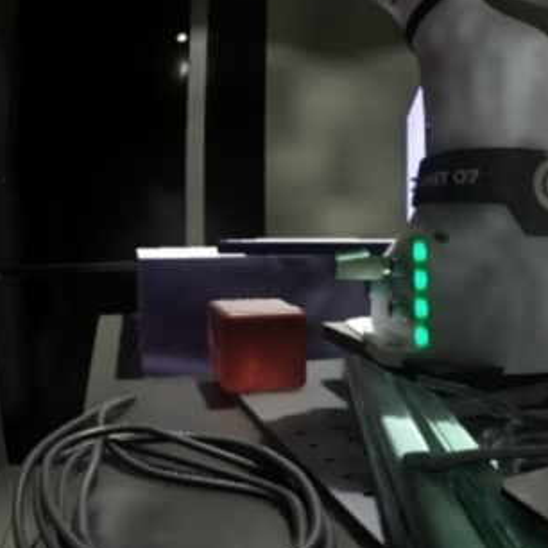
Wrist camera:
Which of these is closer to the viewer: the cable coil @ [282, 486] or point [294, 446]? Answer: the cable coil @ [282, 486]
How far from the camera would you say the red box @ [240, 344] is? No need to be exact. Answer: 46cm
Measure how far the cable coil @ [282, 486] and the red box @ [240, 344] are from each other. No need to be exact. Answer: 19cm
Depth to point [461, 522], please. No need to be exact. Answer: 16cm
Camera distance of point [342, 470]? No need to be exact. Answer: 30cm
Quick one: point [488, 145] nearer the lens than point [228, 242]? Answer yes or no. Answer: yes
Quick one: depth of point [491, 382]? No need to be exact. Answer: 31cm
